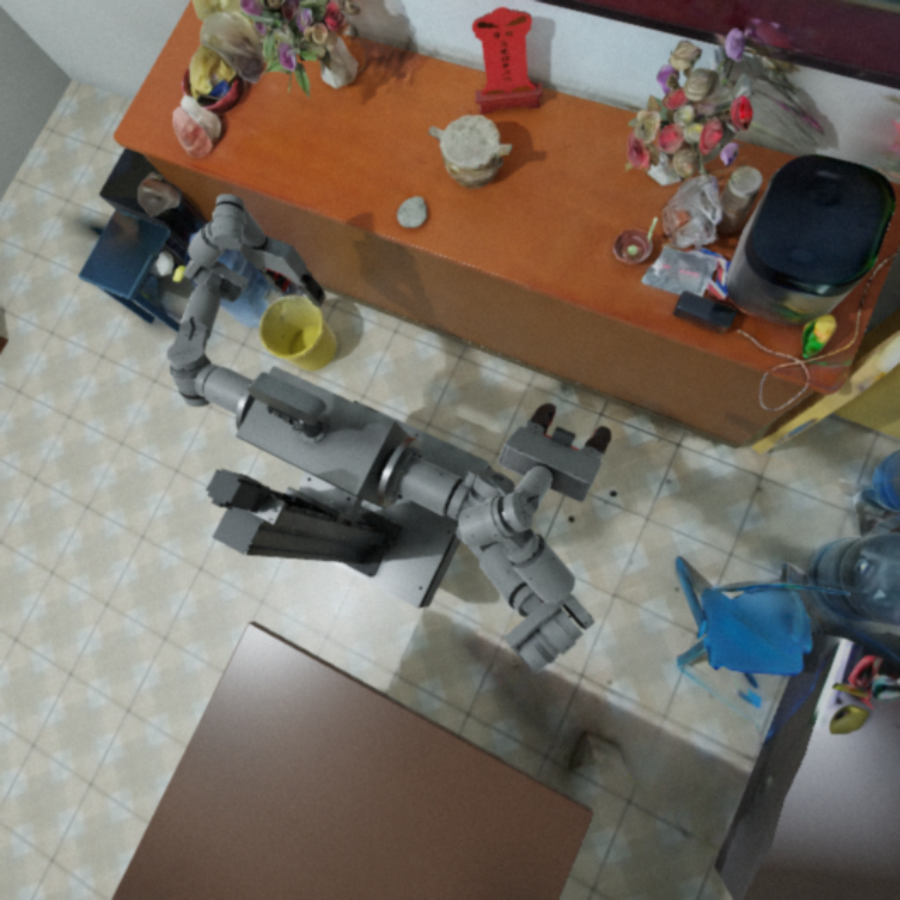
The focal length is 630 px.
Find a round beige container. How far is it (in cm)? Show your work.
Location: (460, 141)
Edge pixels: (444, 162), (499, 134)
Span in the image = sqrt((499 - 444)^2 + (162 - 134)^2) = 62 px
True span ≈ 16.1 cm
Depth = focal length * true span / span in the image = 630 * 16.1 / 62 = 163.6 cm
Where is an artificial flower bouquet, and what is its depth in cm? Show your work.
Location: (693, 125)
Edge pixels: (648, 101), (752, 108)
Span in the image = sqrt((752 - 648)^2 + (108 - 101)^2) = 104 px
True span ≈ 22.4 cm
Depth = focal length * true span / span in the image = 630 * 22.4 / 104 = 135.7 cm
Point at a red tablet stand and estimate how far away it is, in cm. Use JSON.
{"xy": [497, 27], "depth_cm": 154.0}
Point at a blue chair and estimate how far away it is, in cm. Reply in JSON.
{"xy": [774, 609], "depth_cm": 191.6}
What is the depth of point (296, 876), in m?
1.529
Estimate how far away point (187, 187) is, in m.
2.227
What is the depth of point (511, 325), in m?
2.114
